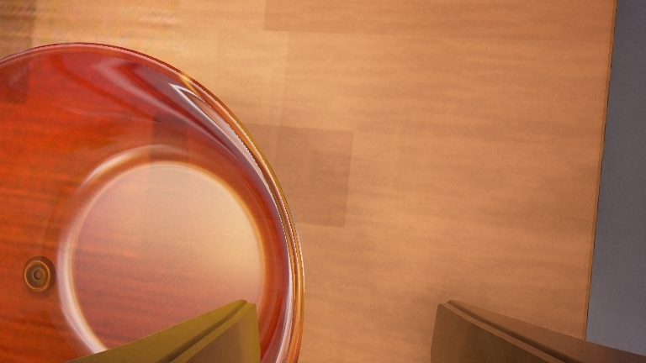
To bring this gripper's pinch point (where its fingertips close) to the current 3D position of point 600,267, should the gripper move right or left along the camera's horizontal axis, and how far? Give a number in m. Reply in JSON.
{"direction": "right", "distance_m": 0.254}

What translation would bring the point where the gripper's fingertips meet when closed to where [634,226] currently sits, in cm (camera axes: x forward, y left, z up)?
(50.9, -28.3, -2.1)

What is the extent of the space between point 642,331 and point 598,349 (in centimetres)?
62.3

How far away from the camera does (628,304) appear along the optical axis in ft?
1.970

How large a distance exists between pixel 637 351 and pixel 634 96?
0.235 meters

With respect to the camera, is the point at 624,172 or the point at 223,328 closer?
the point at 223,328

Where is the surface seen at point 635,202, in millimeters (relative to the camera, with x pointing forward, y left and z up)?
(600, -287, -19)

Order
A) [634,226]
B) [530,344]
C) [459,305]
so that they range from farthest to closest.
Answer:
1. [634,226]
2. [459,305]
3. [530,344]

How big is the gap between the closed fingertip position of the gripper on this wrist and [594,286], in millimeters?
579

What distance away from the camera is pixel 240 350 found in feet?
0.238

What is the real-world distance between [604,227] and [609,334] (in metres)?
0.099

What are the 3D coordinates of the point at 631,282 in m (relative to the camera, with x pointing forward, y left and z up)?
(0.600, -0.283, -0.093)

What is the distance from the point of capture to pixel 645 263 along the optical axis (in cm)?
59.8

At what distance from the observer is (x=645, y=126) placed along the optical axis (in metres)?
0.600

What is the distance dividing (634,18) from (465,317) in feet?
2.031

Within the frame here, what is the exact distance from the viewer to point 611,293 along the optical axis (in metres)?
0.604

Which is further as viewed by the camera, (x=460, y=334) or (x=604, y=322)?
(x=604, y=322)

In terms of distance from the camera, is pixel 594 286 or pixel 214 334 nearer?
pixel 214 334

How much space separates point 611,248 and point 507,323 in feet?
1.959

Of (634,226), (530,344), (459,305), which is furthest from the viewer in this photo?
(634,226)

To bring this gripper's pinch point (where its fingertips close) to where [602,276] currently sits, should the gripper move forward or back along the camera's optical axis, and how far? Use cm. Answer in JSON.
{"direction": "forward", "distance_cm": 51.5}

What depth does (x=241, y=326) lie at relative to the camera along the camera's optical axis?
2.87 inches

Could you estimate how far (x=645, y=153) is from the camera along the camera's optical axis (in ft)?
1.966

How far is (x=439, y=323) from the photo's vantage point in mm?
87

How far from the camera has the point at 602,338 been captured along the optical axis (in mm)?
605

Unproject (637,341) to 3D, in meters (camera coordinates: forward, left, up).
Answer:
(0.598, -0.288, -0.147)

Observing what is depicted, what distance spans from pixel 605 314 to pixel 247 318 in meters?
0.602
